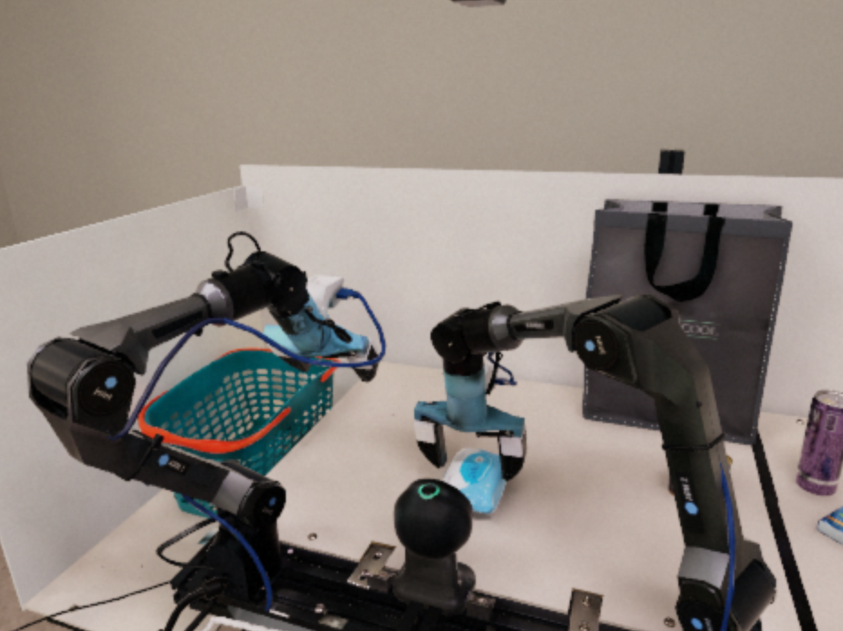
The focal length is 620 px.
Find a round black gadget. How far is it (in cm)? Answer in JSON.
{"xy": [433, 539], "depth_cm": 71.5}
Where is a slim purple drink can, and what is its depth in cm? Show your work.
Position in the image: (836, 422)
Opposite edges: (812, 495), (838, 390)
Span in pixels = sqrt((838 - 812)^2 + (495 - 390)^2) = 108 px
Physical span ≈ 16.5 cm
Distance = focal length * physical span / span in pixels = 620 * 16.5 / 108 = 94.7 cm
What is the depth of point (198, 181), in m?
2.475
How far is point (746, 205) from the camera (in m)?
1.055
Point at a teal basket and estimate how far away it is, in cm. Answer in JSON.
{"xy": [292, 413], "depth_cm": 116.3}
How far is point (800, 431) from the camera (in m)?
1.121
